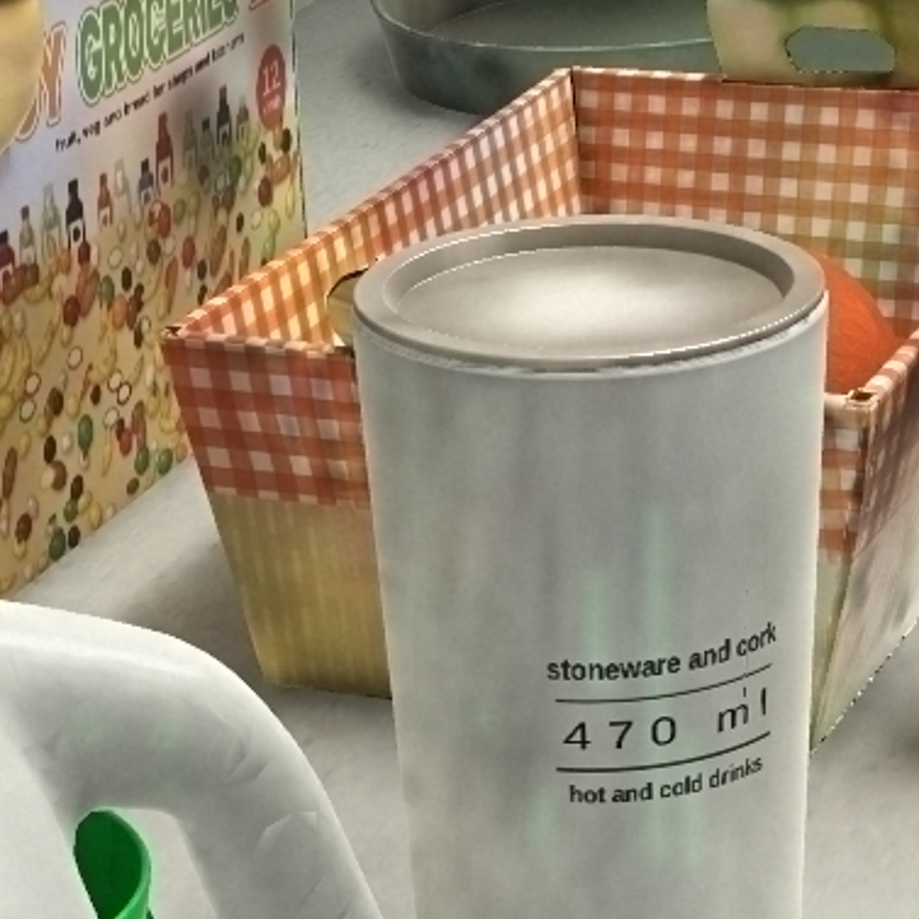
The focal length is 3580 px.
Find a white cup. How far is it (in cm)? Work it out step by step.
Pixel: (647, 893)
Edge pixels: (395, 727), (809, 717)
Apparent size = sqrt((809 - 395)^2 + (727 - 717)^2) = 414 px
Actual size: about 7.8 cm
Depth = focal length * actual size / apparent size = 3580 * 7.8 / 414 = 67.4 cm
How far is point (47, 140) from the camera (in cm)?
96.0
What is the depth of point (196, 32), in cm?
103.8
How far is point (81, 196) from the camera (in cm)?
98.1
